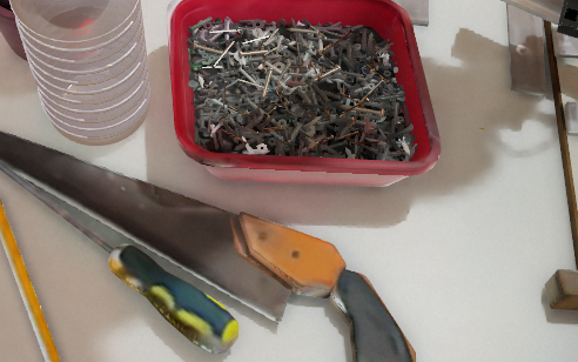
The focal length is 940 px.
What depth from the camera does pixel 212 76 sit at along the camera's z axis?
765 millimetres

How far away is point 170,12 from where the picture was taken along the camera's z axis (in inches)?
30.02

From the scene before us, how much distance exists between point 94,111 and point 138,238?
10.4 centimetres

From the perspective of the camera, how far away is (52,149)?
767 mm

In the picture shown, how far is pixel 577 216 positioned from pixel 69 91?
414 millimetres

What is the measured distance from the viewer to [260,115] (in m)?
0.747

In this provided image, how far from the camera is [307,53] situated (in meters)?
0.777

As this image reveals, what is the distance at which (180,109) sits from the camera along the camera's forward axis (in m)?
0.721

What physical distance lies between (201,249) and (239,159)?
8.1 centimetres

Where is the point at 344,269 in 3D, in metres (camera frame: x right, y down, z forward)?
(0.043, 0.068, 0.721)

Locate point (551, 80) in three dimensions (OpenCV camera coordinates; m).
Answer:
(0.234, -0.089, 0.838)

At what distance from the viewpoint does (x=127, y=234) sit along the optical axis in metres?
0.736

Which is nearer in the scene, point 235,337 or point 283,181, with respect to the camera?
point 235,337

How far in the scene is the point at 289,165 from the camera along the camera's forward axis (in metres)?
0.707

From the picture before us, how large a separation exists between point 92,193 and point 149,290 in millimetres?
105

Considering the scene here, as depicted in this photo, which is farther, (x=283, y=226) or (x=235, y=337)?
(x=283, y=226)
